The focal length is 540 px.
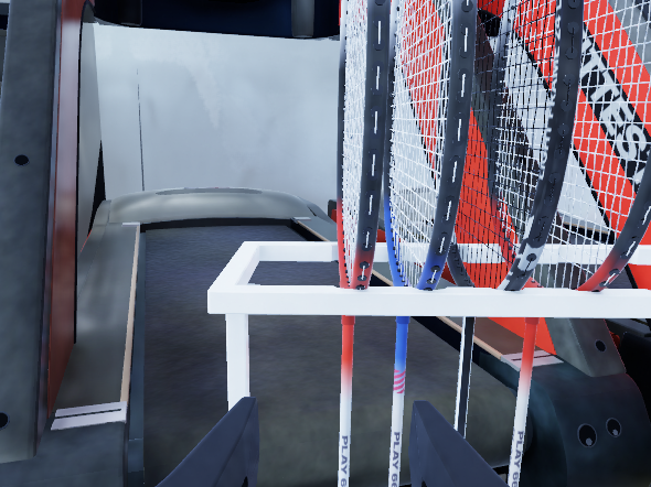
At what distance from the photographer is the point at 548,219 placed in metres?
0.239

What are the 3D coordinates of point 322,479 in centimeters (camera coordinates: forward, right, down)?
(72.4, -0.4, 31.7)

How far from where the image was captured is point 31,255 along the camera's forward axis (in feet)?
2.344

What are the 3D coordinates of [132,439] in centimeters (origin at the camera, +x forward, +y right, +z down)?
(72.6, -25.9, 26.4)

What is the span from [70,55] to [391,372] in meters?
0.841

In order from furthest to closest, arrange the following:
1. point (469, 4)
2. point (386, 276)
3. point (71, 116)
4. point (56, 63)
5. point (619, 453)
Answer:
point (386, 276) → point (71, 116) → point (56, 63) → point (619, 453) → point (469, 4)

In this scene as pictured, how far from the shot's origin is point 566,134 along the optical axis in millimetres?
224

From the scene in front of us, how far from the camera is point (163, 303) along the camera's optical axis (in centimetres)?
122.3

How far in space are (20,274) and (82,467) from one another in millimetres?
261

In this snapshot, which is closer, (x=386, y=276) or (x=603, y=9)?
(x=603, y=9)

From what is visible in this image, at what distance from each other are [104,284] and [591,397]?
3.349ft

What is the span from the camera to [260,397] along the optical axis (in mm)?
809

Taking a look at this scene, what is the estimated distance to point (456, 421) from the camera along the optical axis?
14.14 inches

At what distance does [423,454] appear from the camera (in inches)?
3.71

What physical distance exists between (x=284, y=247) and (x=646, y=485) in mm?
775

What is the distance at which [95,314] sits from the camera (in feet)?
3.473

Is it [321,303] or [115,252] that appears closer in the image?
[321,303]
